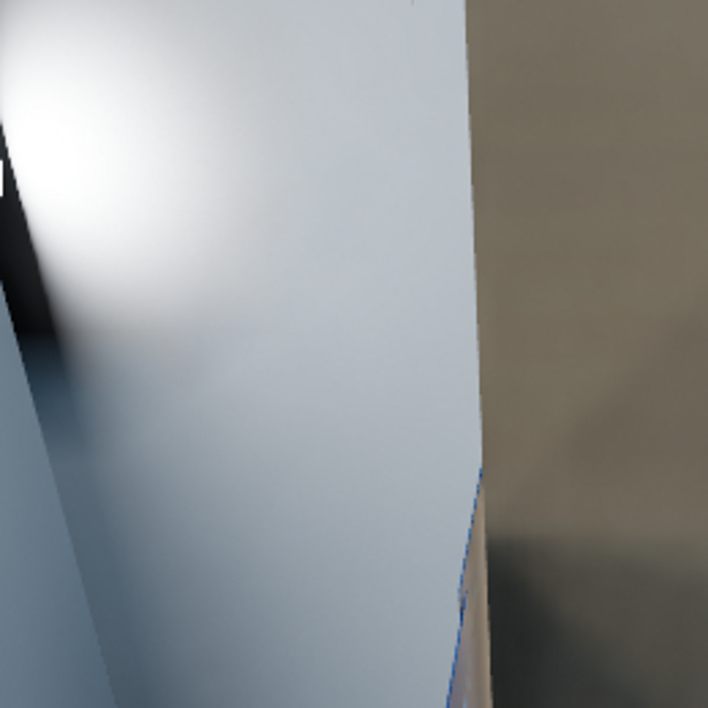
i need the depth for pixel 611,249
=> around 105 millimetres
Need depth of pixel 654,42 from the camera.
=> around 97 millimetres
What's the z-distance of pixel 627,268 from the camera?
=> around 105 millimetres
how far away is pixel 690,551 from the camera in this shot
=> around 117 millimetres
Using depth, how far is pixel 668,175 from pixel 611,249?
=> around 8 millimetres
